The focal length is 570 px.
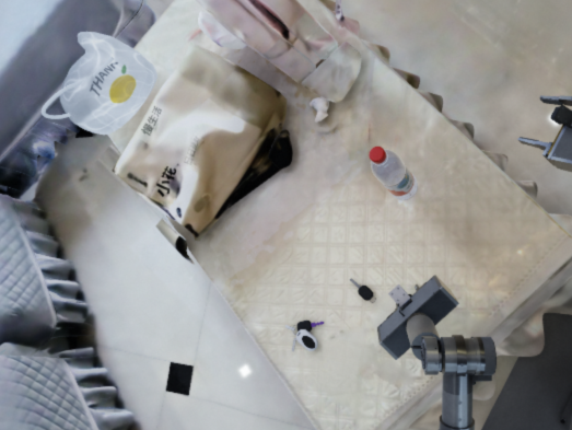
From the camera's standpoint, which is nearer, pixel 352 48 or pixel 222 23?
pixel 222 23

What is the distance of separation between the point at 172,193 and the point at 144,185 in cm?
10.4

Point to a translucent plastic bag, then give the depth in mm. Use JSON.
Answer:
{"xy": [121, 90], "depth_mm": 1578}

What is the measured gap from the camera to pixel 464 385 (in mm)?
829

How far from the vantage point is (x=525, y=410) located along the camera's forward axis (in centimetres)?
137.7

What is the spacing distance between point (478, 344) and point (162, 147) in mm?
964

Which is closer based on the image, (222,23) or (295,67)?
(222,23)

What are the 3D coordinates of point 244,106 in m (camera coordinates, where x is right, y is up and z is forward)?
(-0.098, 0.257, 1.371)

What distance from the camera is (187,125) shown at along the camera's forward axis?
145.0cm

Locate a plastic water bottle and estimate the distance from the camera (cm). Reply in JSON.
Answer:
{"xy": [405, 187], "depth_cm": 118.7}

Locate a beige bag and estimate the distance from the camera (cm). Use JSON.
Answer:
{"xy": [228, 124], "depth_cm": 137.4}

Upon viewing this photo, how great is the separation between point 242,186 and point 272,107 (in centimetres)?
21.0

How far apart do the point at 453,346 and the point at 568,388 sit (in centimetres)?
71.6

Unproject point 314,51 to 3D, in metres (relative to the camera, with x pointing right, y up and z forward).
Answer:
(0.069, 0.396, 1.398)

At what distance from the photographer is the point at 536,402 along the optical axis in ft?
4.497

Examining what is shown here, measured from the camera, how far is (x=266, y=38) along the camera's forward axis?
1.307 metres

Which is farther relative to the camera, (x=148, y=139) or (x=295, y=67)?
(x=148, y=139)

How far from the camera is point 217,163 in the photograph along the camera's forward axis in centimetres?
139.6

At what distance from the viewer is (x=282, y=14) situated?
1.281 meters

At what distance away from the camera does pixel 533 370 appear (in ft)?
4.560
